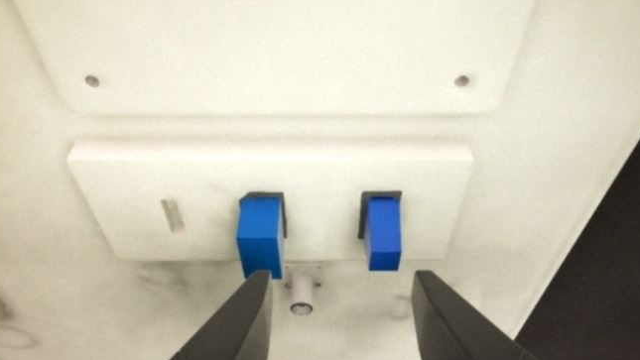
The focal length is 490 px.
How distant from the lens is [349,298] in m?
0.207

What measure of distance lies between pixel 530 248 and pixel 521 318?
55mm

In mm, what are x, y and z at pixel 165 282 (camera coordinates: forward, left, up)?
(199, 63, -42)

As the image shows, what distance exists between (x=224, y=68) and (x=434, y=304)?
0.236ft

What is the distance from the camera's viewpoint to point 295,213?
15.4 cm

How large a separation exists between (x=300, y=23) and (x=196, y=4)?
0.074ft

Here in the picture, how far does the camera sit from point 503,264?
0.190m

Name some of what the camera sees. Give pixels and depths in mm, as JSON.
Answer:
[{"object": "small blue upright block", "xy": [379, 231], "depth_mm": 142}]

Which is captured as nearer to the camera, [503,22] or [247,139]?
[503,22]

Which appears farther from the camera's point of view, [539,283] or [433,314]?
[539,283]

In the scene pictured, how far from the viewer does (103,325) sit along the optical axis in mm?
225

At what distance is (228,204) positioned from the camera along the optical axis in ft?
0.497

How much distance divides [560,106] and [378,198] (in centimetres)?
5.7

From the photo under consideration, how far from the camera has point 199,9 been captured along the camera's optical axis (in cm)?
10.6

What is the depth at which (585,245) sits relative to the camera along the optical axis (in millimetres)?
191

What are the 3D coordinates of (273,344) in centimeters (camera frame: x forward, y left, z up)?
(23.9, 2.3, -8.1)

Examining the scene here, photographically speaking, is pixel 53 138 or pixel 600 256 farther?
pixel 600 256

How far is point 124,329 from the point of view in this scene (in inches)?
8.97
